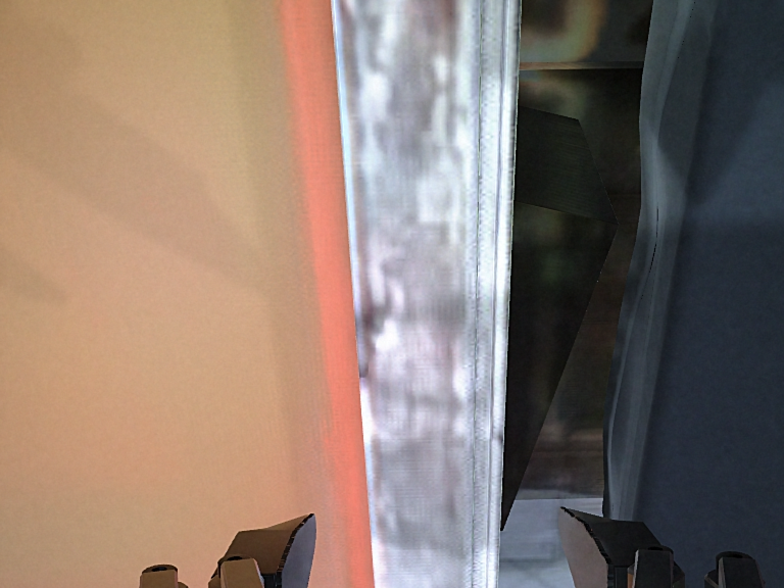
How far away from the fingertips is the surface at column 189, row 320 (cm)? 9 centimetres
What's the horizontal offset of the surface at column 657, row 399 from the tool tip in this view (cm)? right by 7 centimetres
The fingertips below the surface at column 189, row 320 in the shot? yes
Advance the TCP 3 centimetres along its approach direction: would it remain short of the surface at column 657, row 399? yes
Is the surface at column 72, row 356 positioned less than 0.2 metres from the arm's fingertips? yes
